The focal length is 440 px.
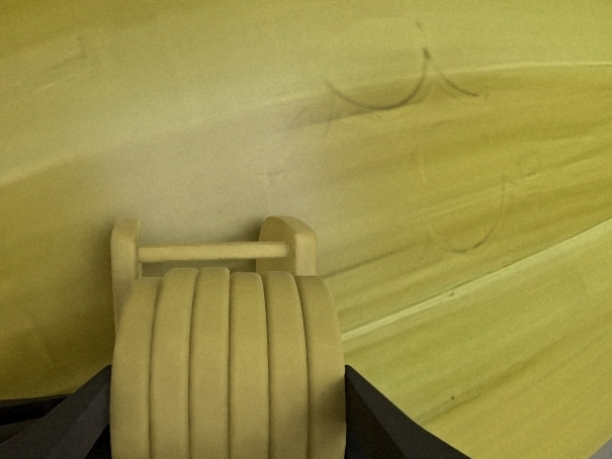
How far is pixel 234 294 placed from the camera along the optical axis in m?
0.11

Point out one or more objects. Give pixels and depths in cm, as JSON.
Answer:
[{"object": "light wooden coaster holder", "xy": [289, 236], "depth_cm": 17.3}]

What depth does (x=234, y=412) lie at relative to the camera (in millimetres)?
89

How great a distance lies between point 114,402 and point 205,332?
1.06 inches

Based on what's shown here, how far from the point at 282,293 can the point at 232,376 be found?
0.089ft

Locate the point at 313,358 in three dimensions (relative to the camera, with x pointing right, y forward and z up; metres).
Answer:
(0.002, 0.098, -0.030)

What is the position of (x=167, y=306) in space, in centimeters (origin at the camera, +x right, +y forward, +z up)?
(-3.3, 10.1, -1.9)

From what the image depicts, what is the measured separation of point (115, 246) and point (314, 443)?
9.8 cm

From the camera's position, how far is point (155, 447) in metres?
0.09

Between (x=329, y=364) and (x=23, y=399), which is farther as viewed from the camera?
(x=23, y=399)

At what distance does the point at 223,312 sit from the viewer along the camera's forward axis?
10.2cm

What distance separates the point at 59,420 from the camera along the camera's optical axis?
0.07 meters

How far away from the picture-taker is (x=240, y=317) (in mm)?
102

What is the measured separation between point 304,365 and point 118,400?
43 mm

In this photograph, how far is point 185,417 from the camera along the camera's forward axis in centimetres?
8.8

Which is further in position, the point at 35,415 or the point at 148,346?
the point at 35,415

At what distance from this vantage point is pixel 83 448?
0.222ft

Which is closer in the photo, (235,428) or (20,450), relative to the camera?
(20,450)
